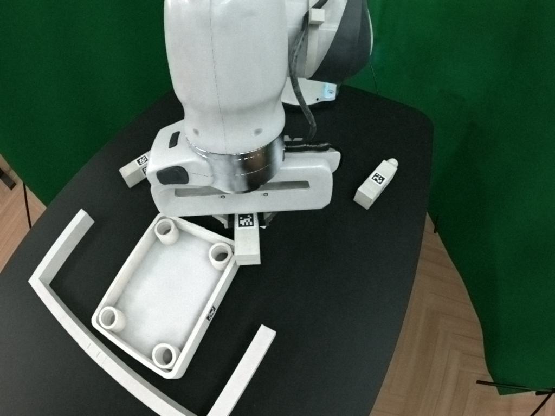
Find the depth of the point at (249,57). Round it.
6 inches
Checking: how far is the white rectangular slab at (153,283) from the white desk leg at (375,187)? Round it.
15 inches
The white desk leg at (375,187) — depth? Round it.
17 inches
